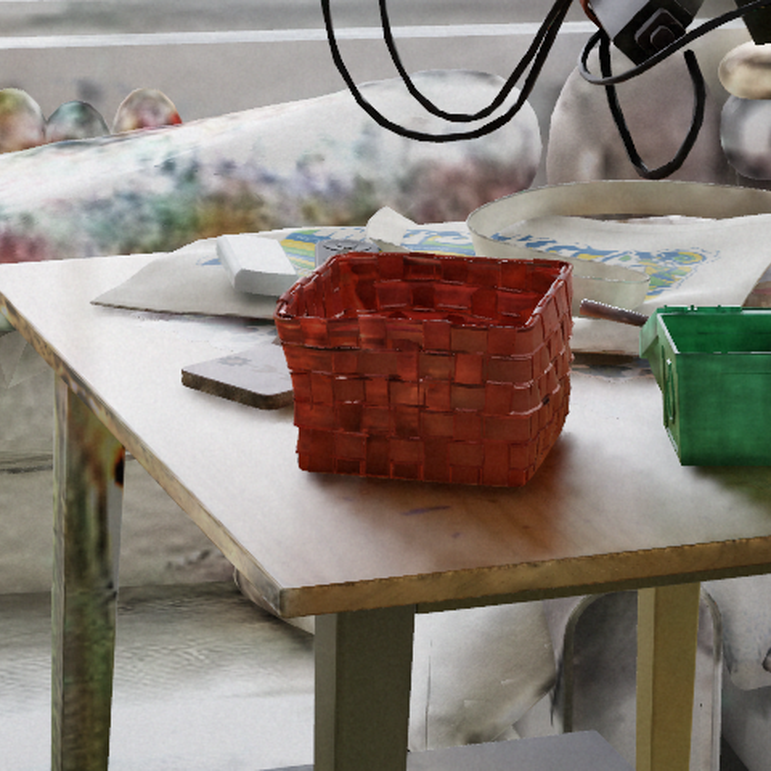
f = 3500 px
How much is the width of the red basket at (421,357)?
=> 0.15 m
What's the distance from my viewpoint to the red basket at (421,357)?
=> 1.69 m
